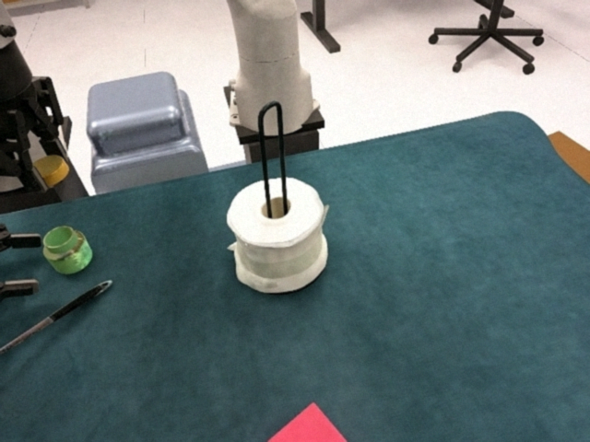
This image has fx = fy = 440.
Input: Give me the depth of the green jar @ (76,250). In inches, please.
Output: ~24.9 inches.
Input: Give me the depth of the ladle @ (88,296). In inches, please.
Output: ~23.8 inches.
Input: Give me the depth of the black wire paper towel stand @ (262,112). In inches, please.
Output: ~17.7 inches.
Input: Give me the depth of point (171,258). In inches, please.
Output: ~26.0 inches.
